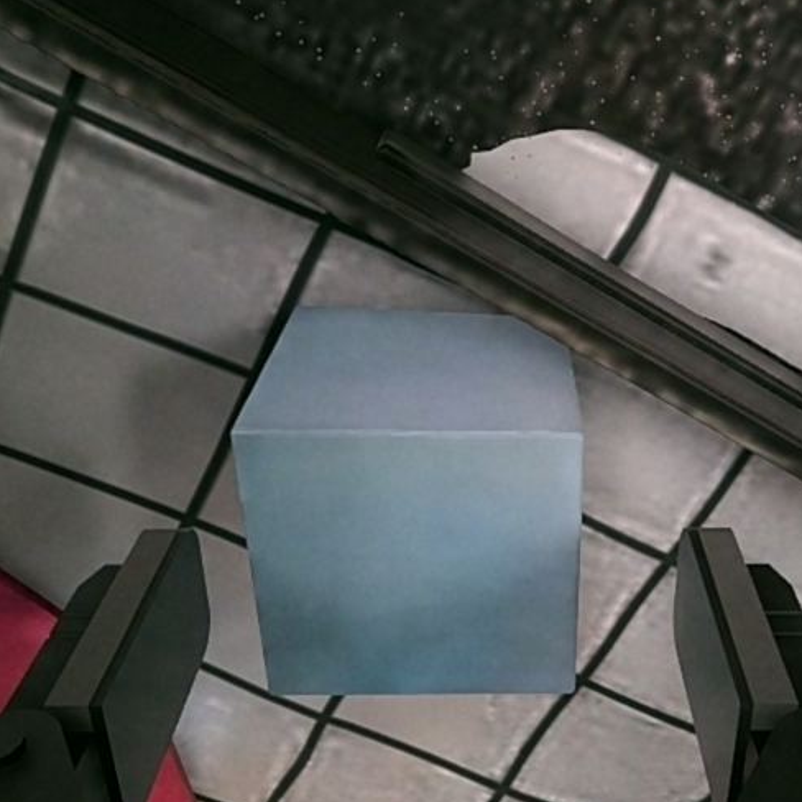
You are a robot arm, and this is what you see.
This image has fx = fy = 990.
Prompt: How far off are the gripper fingertips from pixel (715, 96)?
Response: roughly 3.6in

Prompt: To line the hand up with pixel (318, 166), how far left or right, and how far up or down?
Response: left: 0.7in; up: 2.3in

Prompt: From the wrist camera's point of view, how high or low is pixel (459, 125) relative to the gripper's aim?
Response: up: 2.3in

Prompt: By how much should the gripper move forward to bring its tips level with pixel (459, 125)?
Response: roughly 1.8in

Prompt: Pixel (318, 166): how far in front of the fingers, along the direction the hand points?
Response: roughly 0.6in

Prompt: Please report the left/right offset of pixel (459, 125) from the gripper.
Response: right: 0.1in

